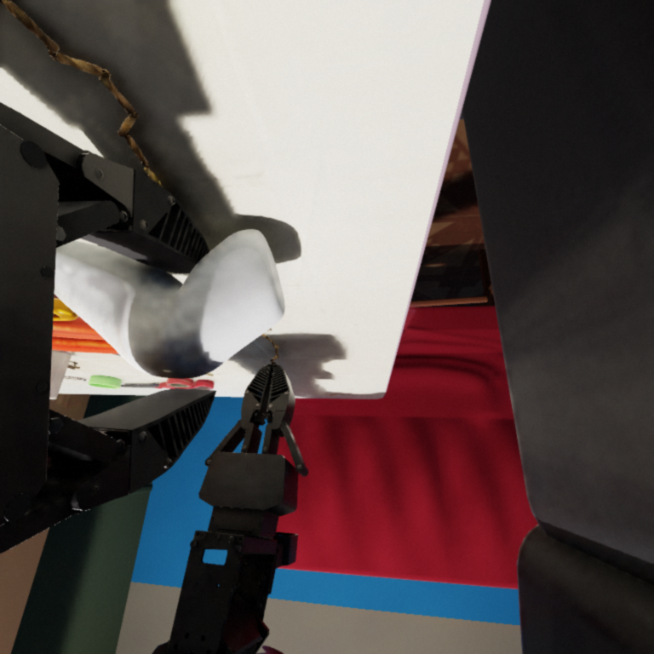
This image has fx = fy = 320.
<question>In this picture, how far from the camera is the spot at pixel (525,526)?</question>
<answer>830 mm</answer>
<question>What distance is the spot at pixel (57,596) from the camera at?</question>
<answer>1219 mm</answer>
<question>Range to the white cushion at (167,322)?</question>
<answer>135 mm</answer>
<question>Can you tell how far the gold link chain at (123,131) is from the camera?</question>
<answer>115 mm</answer>
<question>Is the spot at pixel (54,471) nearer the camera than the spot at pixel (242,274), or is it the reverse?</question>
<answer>The spot at pixel (54,471)</answer>
